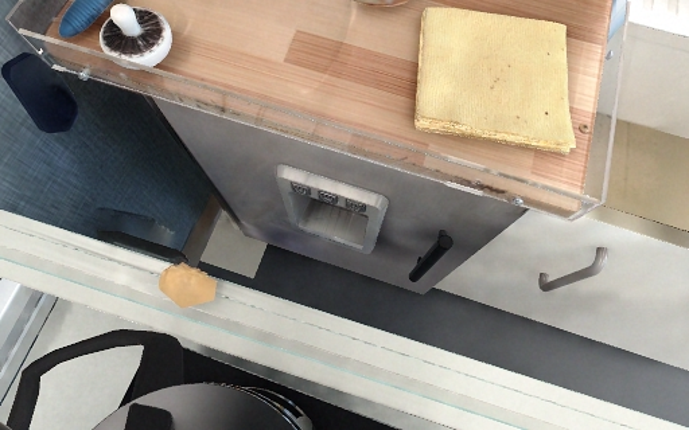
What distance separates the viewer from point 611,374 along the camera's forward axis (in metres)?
0.730

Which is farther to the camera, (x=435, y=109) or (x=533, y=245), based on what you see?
(x=533, y=245)

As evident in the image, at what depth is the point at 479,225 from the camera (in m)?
0.390

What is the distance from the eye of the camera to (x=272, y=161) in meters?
0.410

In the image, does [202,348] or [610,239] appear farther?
[610,239]

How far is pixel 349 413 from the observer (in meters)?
0.227

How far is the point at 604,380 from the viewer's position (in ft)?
2.382

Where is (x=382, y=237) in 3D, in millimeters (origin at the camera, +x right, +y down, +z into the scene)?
(46, 27, 515)

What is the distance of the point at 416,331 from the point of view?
2.450 feet

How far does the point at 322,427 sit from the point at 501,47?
27.5 cm

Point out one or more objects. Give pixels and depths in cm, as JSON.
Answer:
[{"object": "blue handled spoon", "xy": [89, 14], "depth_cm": 30.0}, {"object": "folded yellow cloth", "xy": [493, 62], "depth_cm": 30.1}]

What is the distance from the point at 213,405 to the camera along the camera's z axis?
0.486 feet

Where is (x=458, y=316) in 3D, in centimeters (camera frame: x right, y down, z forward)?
(20.1, 18.0, 75.7)

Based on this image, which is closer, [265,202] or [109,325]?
[109,325]

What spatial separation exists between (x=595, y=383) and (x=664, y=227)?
0.492m

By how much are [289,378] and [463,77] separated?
23.5 cm

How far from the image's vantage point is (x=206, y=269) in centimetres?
77.5

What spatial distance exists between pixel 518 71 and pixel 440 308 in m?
0.535
